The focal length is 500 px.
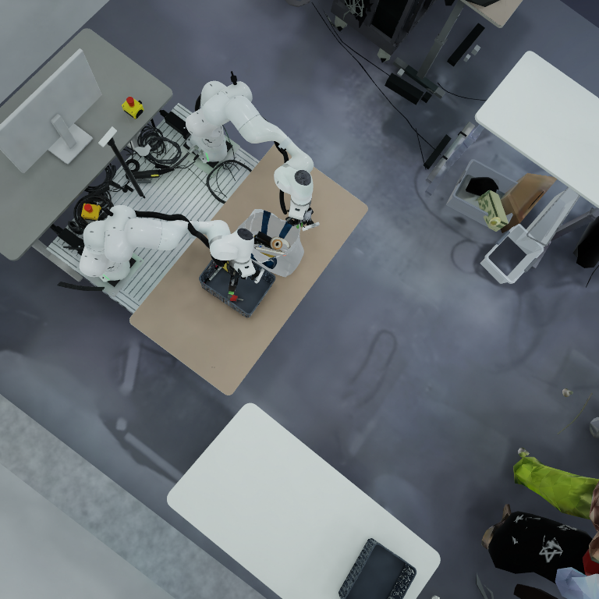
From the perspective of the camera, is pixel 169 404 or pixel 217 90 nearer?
pixel 217 90

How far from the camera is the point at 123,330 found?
3234 millimetres

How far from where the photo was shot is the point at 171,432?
10.322 feet

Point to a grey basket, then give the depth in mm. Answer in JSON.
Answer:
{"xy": [384, 575], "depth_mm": 2297}

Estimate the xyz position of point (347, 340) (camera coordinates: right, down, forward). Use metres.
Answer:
(0.323, 0.276, 3.397)

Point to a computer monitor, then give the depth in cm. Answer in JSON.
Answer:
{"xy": [41, 109], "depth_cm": 221.1}

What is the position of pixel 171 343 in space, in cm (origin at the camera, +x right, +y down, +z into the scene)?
(-60.7, 20.8, 238.3)

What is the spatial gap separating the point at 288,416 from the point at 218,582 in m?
1.050

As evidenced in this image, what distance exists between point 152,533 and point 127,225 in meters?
2.033

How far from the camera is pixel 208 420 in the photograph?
3.187m

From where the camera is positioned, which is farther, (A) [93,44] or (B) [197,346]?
(A) [93,44]

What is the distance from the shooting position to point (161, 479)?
3.086 metres

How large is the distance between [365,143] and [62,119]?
2.120m

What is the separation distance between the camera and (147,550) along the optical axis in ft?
9.835

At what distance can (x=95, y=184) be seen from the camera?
3.402 metres

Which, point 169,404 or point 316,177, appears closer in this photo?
point 316,177

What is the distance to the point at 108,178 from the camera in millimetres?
2614

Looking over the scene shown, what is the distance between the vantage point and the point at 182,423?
3.165 metres

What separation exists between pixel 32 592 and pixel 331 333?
2.101 m
